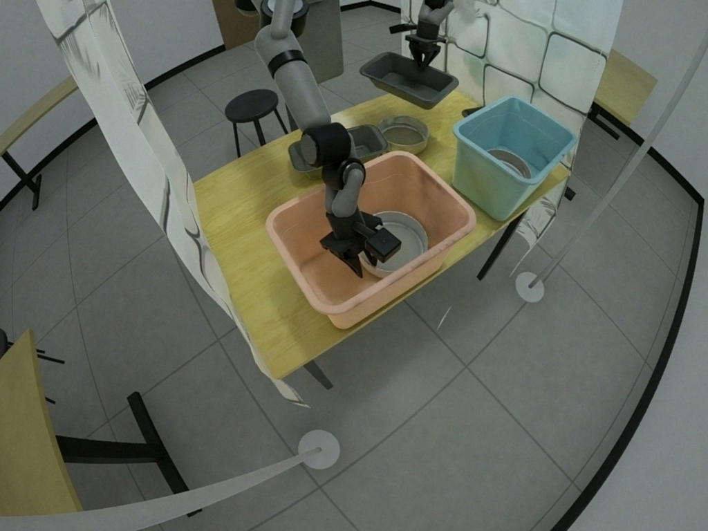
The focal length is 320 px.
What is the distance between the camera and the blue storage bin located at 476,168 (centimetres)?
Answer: 66.4 cm
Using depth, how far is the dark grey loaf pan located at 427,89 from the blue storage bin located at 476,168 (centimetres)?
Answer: 27.2 cm
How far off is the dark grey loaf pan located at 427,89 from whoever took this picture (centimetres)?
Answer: 74.3 cm
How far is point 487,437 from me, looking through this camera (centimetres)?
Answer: 112.3 cm
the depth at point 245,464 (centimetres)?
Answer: 110.2 cm
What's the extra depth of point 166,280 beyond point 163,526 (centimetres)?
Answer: 61.5 cm
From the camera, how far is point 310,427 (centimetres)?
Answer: 118.4 cm
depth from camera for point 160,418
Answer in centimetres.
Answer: 118.5 cm
